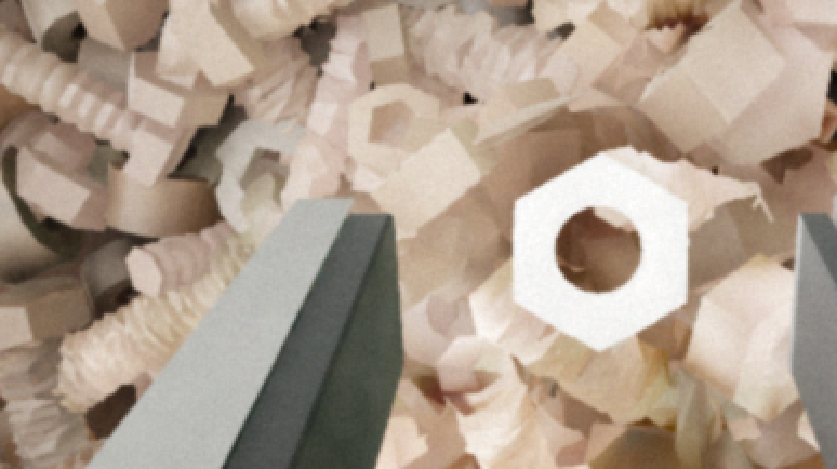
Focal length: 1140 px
Query: Depth to the white hex nut near (636, 297), please. Answer in inches. Format: JSON
Result: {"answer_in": 3.3}
Query: need width of the white hex nut near (636, 297)
Answer in inches. Format: JSON
Result: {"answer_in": 0.5}
